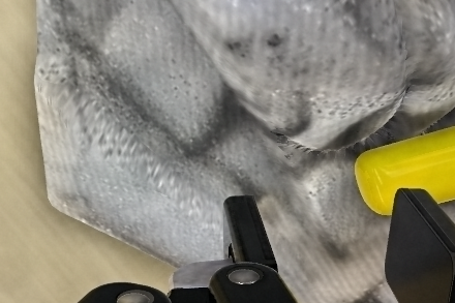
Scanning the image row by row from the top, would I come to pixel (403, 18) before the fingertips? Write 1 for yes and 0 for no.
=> 1.
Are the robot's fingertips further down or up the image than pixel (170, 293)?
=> The robot's fingertips are further up in the image.
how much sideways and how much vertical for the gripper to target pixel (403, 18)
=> Adjust 2.4 centimeters right and 4.0 centimeters up.
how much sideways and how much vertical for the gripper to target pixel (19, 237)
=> Adjust 8.4 centimeters left and 4.2 centimeters down.
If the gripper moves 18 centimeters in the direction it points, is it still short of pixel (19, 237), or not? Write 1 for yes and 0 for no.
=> 0
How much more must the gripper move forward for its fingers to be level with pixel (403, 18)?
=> Around 3.9 centimeters forward.
